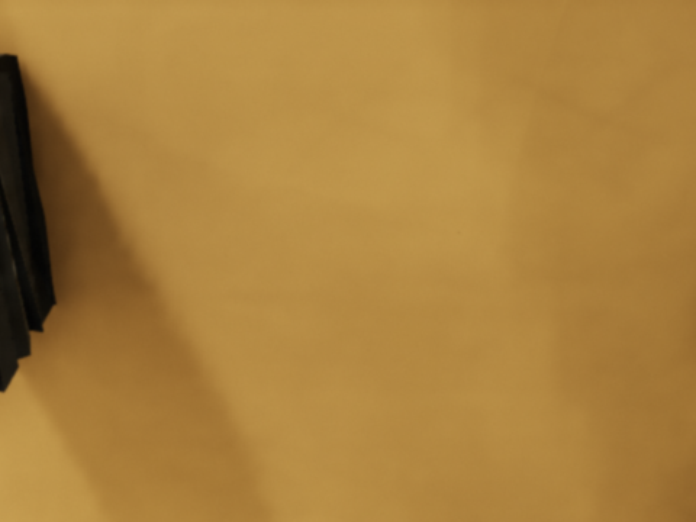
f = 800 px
Find the distance between point (87, 89) and the camera.
A. 5 inches
B. 3 inches
=> B
Find the distance between point (224, 403) and the camera.
A. 4 inches
B. 13 inches
C. 7 inches
D. 2 inches
=> A
Find the distance between point (195, 335) and the camera.
A. 2 inches
B. 3 inches
C. 5 inches
D. 1 inch
=> B
Find the distance between point (335, 263) and the camera.
A. 3 inches
B. 5 inches
=> A
Find the distance between point (456, 224) and the camera.
=> 3 inches.
Find the distance between point (100, 274) and the camera.
=> 3 inches.
Estimate how far from the lens point (106, 197) is.
A. 3 inches
B. 11 inches
C. 6 inches
D. 2 inches
=> A
